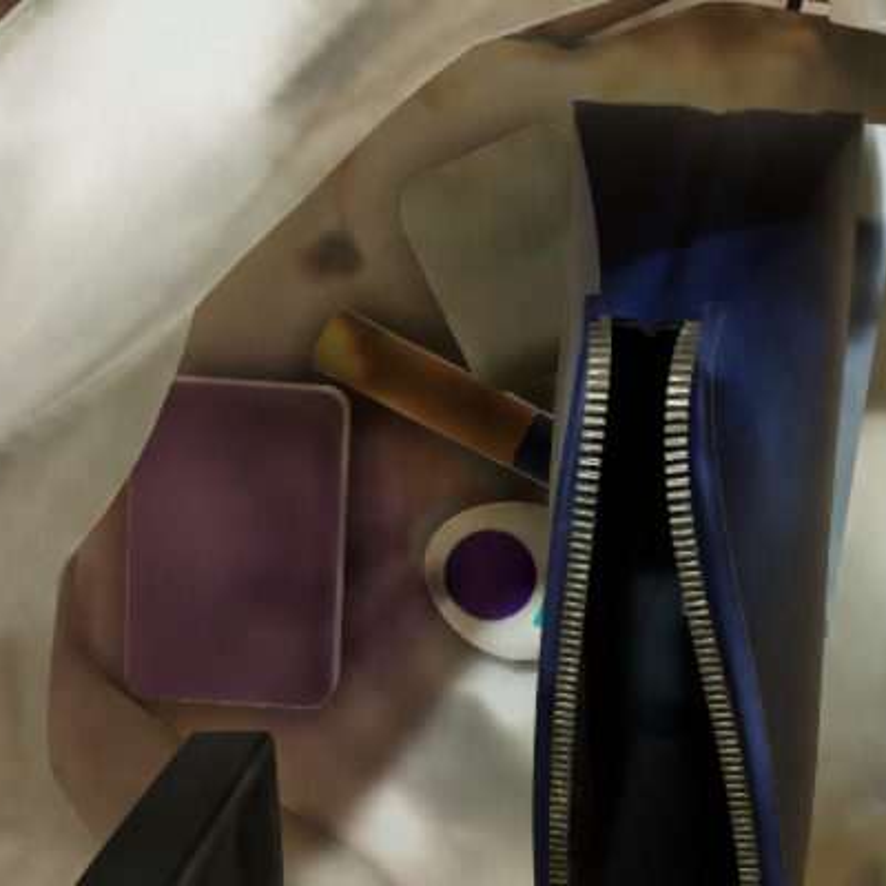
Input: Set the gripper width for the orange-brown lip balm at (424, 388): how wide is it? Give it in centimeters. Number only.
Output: 1.6
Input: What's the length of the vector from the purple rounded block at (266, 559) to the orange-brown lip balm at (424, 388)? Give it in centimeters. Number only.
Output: 5.5
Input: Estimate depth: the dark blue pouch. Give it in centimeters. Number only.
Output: 24.4
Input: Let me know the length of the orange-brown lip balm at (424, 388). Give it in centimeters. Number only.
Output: 5.2
